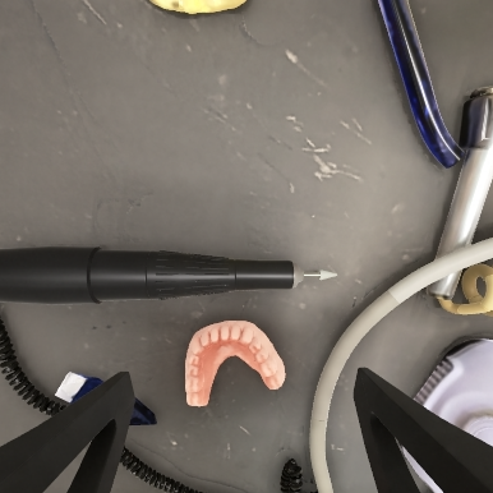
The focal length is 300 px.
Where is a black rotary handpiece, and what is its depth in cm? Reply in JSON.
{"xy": [68, 277], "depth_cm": 14.1}
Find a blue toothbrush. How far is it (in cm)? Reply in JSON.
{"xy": [423, 106], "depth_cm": 14.9}
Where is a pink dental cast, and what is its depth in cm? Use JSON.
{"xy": [204, 340], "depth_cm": 16.4}
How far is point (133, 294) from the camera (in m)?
0.150
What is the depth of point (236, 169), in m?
0.161
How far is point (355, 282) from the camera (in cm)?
18.4
